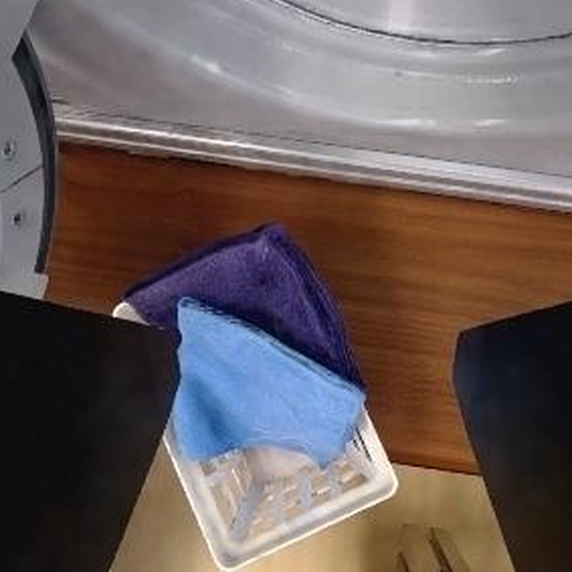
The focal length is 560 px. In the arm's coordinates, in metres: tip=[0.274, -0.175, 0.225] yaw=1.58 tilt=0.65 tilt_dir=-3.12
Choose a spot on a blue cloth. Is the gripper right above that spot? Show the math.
Blue cloth: pixel (233, 368)
Spot straight below the gripper: (325, 336)
Gap right in the image ≈ -0.046 m
Gap up in the image ≈ -0.017 m
Image right, in the arm's axes = (cos(yaw), sin(yaw)) = (cos(1.58), sin(1.58)) = (-0.009, 1.000)
Image up, in the arm's axes = (-sin(yaw), cos(yaw)) = (-1.000, -0.009)
Move = gap right * image right + gap up * image up = -0.046 * (-0.009, 1.000) + (-0.017) * (-1.000, -0.009) = (0.017, -0.046) m
Target = tip + move = (0.274, -0.175) + (0.017, -0.046) = (0.291, -0.221) m
Distance to move = sqrt(0.017^2 + (-0.046)^2) = 0.049 m
Lined up (within 0.02 m)? 0.049 >= 0.02, so no
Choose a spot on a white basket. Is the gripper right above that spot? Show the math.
White basket: pixel (277, 463)
Spot straight below the gripper: (325, 336)
Gap right in the image ≈ -0.030 m
Gap up in the image ≈ -0.080 m
Image right, in the arm's axes = (cos(yaw), sin(yaw)) = (cos(1.58), sin(1.58)) = (-0.009, 1.000)
Image up, in the arm's axes = (-sin(yaw), cos(yaw)) = (-1.000, -0.009)
Move = gap right * image right + gap up * image up = -0.030 * (-0.009, 1.000) + (-0.080) * (-1.000, -0.009) = (0.080, -0.029) m
Target = tip + move = (0.274, -0.175) + (0.080, -0.029) = (0.354, -0.204) m
Distance to move = sqrt(0.080^2 + (-0.029)^2) = 0.085 m
Lined up (within 0.02 m)? 0.085 >= 0.02, so no
